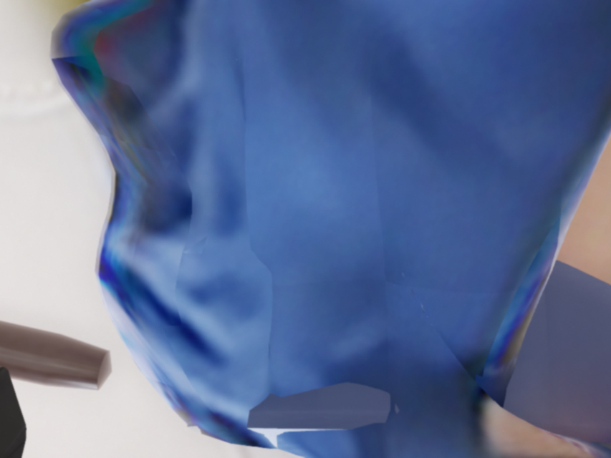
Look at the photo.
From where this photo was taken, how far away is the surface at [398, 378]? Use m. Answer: I'd say 0.16 m.
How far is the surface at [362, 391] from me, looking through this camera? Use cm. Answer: Around 16 cm.
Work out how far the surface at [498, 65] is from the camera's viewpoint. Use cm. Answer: Looks like 13 cm.
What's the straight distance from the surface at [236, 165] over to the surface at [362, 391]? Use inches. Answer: Close to 2 in.
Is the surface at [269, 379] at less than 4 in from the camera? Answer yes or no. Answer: no
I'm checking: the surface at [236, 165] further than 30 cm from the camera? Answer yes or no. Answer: no
